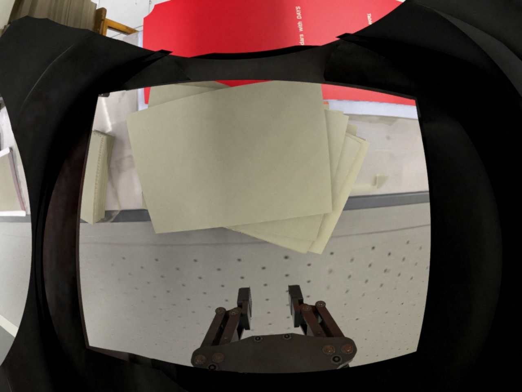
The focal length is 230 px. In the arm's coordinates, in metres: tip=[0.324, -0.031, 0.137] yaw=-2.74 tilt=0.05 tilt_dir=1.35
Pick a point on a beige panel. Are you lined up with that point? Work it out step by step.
Beige panel: at (206, 165)
Spot straight below the gripper: (267, 228)
Offset right in the picture ~ -0.066 m
Offset up in the picture ~ 0.082 m
Picture right, in the arm's axes = (cos(yaw), sin(yaw)) = (cos(-2.74), sin(-2.74)) = (-0.920, -0.391)
Picture up, in the arm's axes = (-sin(yaw), cos(yaw)) = (0.391, -0.920)
Move = offset right * picture right + offset up * picture up = -0.066 * (-0.920, -0.391) + 0.082 * (0.391, -0.920) = (0.093, -0.050) m
Goal = tip + move = (0.324, -0.031) + (0.093, -0.050) = (0.417, -0.081) m
Distance to move = sqrt(0.093**2 + (-0.050)**2) = 0.106 m
Lined up (within 0.02 m)? 0.106 >= 0.02, so no
